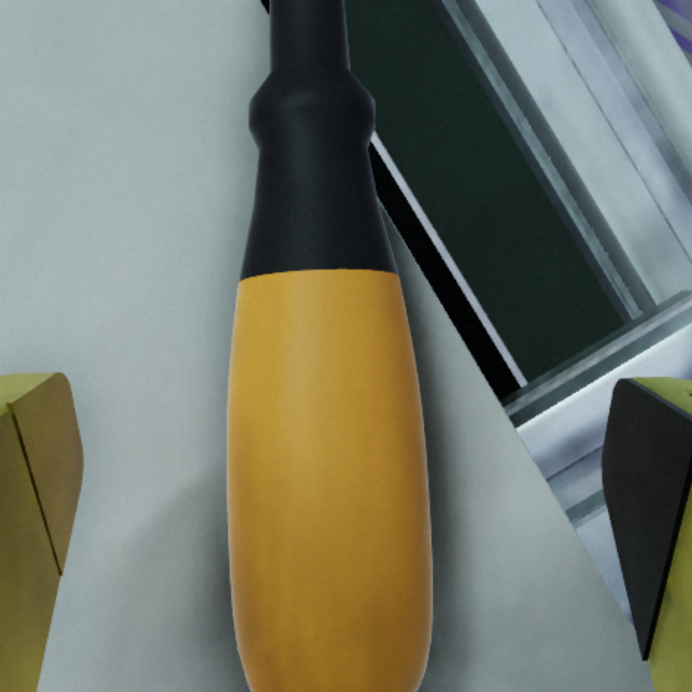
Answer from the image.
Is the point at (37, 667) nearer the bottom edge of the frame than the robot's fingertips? yes
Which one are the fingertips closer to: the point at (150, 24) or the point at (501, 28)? point at (150, 24)
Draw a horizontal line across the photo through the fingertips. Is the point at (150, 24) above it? yes
